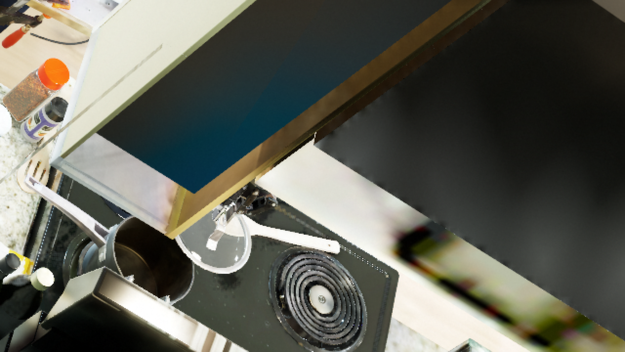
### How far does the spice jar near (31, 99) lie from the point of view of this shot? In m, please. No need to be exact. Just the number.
4.6

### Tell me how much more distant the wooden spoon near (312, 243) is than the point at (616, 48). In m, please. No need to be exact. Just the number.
1.5

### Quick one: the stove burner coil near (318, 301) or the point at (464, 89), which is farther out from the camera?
stove burner coil near (318, 301)

